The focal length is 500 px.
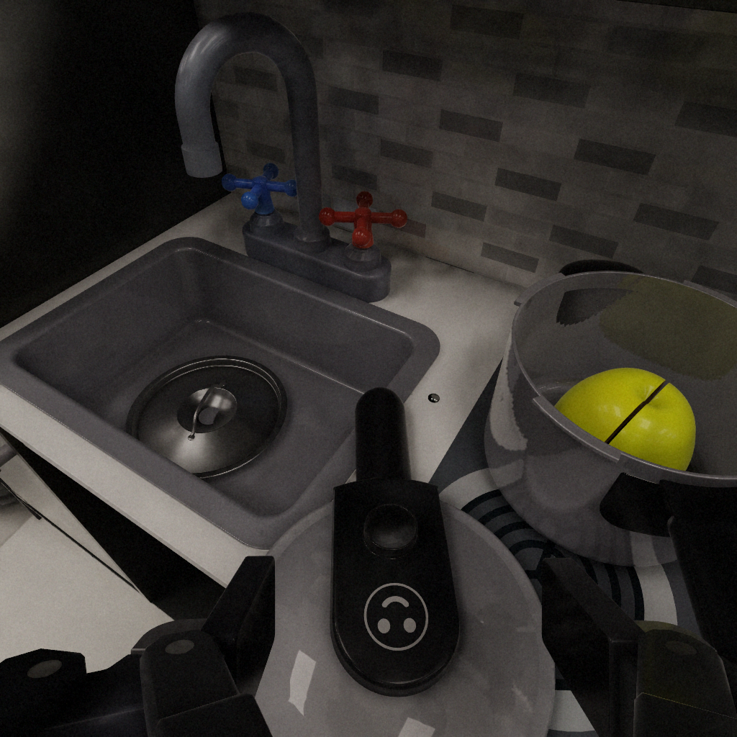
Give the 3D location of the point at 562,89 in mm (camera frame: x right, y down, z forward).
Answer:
(111, -159, 283)

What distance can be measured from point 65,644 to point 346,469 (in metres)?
0.662

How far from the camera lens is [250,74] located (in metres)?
0.388

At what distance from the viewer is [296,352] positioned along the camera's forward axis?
16.40 inches

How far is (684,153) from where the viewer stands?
0.891 feet

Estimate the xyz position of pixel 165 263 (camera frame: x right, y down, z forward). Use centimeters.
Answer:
(-16.7, -8.6, 40.7)

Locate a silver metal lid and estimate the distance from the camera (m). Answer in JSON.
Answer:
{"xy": [214, 444], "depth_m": 0.357}

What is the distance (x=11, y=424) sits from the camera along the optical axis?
0.287 m

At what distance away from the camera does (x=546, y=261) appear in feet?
1.163

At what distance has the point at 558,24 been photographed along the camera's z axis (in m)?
0.266

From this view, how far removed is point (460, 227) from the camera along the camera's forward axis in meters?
0.374

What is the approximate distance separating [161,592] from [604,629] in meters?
0.686

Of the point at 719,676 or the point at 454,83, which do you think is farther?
the point at 454,83

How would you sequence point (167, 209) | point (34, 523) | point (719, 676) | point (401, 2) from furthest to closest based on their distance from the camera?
point (34, 523) > point (167, 209) > point (401, 2) > point (719, 676)

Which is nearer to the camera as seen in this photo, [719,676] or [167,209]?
[719,676]

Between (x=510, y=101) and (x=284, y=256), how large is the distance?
18.7 cm

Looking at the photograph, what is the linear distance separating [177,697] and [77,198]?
0.380 meters

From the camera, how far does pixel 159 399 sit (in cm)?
39.1
